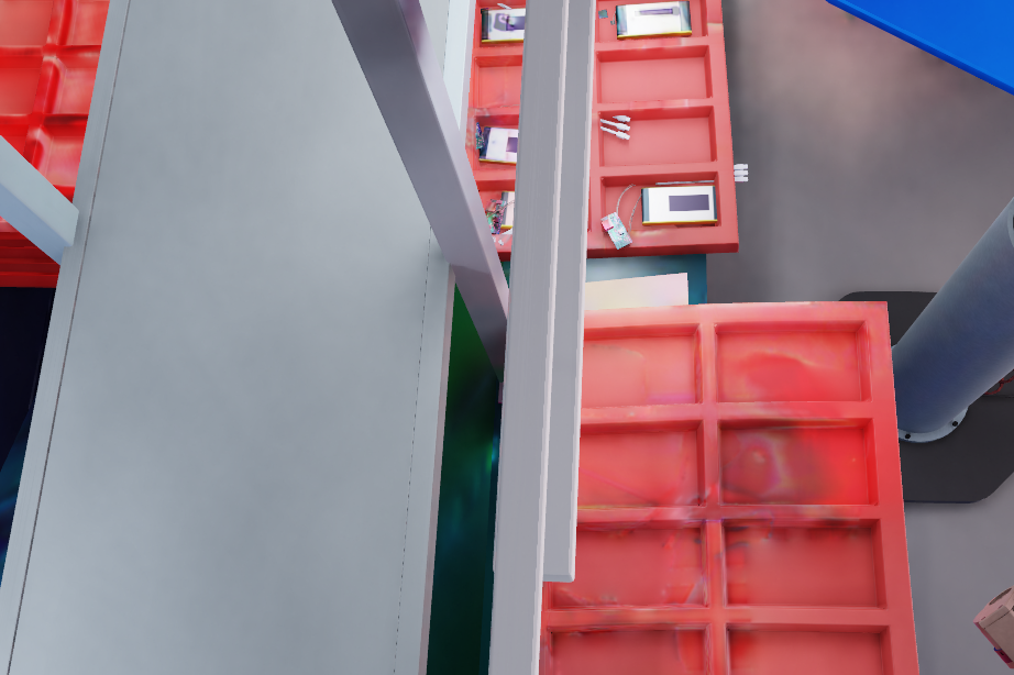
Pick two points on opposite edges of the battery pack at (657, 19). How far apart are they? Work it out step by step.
Physical size: about 12.0 cm
Edges: (610, 23), (690, 17)
Apparent size = sqrt((690 - 610)^2 + (23 - 17)^2) = 80 px
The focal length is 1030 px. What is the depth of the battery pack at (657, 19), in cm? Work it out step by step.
Distance from the camera = focal length * physical size / apparent size = 1030 * 12.0 / 80 = 154.5 cm
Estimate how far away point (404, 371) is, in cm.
98.1
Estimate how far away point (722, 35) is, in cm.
152.1
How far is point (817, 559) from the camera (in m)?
1.061
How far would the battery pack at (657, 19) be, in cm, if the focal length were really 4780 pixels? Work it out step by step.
Distance from the camera = focal length * physical size / apparent size = 4780 * 12.0 / 80 = 717.0 cm
